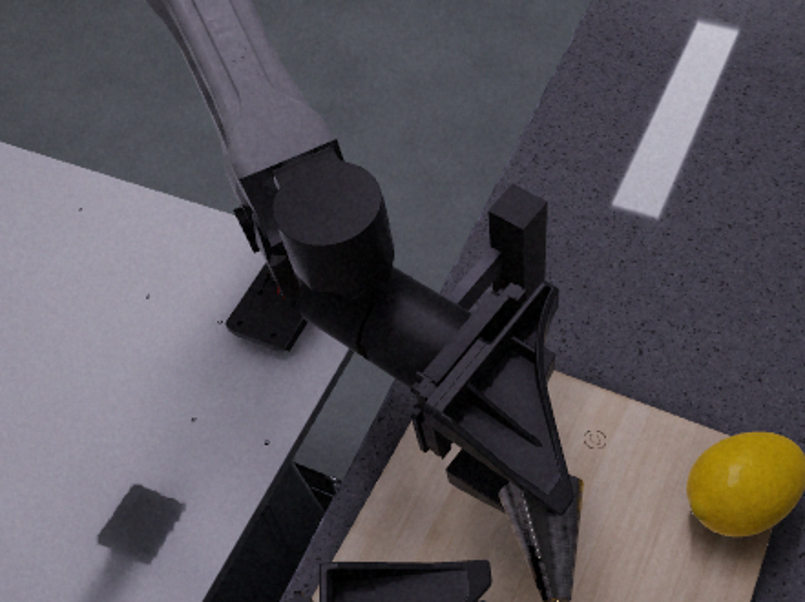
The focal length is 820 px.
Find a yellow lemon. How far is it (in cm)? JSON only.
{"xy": [743, 477], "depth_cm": 53.2}
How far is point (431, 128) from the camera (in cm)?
204.4
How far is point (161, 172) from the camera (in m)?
2.017
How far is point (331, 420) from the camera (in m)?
1.624
